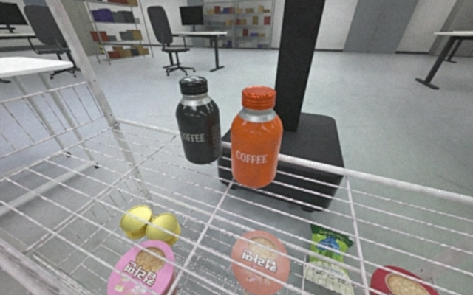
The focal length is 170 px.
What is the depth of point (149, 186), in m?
1.026
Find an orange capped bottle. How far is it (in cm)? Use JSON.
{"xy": [249, 136], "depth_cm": 19.1}
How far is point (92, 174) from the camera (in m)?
1.117
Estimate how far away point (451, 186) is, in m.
1.023
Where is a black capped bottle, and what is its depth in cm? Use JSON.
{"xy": [195, 112], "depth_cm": 22.8}
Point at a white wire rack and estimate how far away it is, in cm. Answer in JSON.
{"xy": [11, 250], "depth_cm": 15.0}
